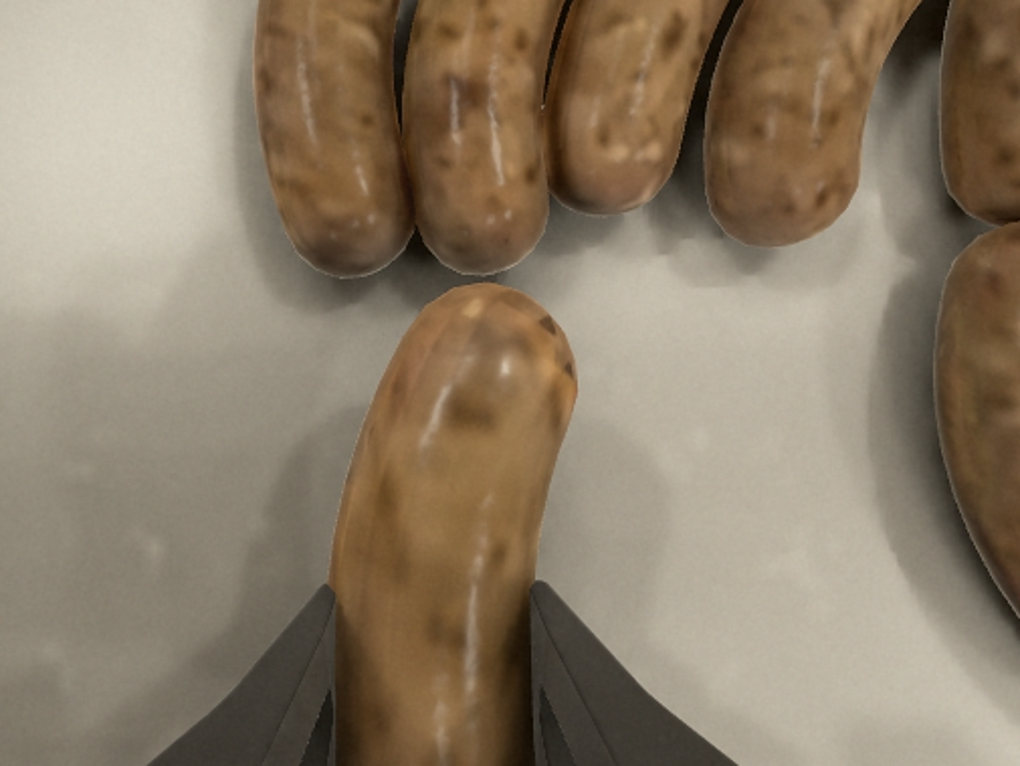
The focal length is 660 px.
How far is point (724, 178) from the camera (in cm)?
15.0
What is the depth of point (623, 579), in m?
0.158
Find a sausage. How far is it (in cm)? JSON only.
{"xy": [427, 445], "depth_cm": 9.4}
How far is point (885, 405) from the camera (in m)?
0.162
